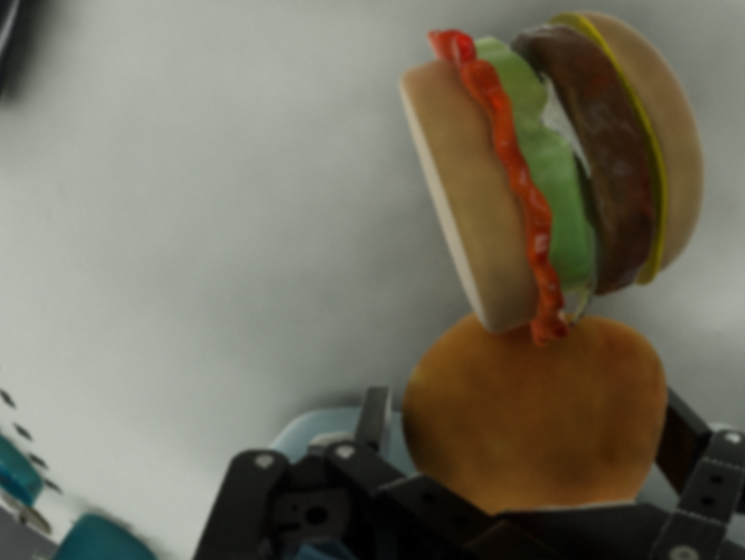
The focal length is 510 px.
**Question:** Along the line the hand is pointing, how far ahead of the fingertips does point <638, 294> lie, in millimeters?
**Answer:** 13mm in the pointing direction.

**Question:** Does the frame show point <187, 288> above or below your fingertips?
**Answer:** Point <187, 288> appears above the fingertips in the frame.

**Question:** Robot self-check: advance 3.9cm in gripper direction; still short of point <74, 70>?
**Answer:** No.

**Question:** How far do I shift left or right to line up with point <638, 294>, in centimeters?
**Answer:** For point <638, 294>: 4.6cm right.

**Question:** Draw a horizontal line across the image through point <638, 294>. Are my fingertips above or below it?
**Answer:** The fingertips appear below point <638, 294> in the image.

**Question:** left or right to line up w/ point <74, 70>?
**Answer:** Looks like left.

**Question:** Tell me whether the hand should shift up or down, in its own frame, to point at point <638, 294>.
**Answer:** You'd move up.

